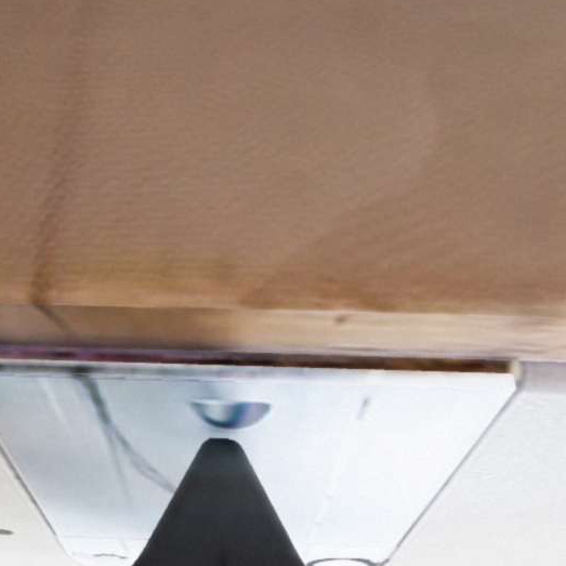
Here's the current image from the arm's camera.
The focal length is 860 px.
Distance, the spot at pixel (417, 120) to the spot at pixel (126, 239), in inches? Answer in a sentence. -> I get 1.5 inches.
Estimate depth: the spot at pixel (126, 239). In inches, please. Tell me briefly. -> Approximately 3.6 inches.
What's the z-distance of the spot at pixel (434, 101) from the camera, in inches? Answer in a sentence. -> The camera is 4.1 inches from the spot at pixel (434, 101).
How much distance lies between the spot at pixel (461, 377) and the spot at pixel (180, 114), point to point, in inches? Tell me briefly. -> 1.8 inches
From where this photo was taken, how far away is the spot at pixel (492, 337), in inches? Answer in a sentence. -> I'd estimate 3.7 inches.
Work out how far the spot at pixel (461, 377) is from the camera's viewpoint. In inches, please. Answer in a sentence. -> The depth is 3.9 inches.
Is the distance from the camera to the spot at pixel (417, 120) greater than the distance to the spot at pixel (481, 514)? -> nope
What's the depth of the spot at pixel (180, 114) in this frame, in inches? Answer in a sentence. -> The depth is 4.0 inches.
